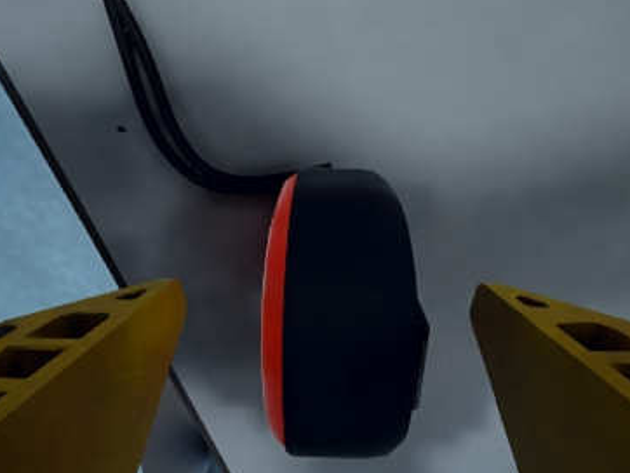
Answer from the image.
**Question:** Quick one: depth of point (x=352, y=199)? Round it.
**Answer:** 8 cm

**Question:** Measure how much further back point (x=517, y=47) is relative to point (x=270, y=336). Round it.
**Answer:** 3 cm

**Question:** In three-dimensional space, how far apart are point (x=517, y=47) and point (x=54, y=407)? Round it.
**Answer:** 16 cm

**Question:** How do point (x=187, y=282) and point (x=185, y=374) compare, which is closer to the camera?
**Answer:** point (x=187, y=282)

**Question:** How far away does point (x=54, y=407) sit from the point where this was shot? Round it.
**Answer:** 6 cm

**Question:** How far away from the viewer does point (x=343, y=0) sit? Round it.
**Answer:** 10 cm

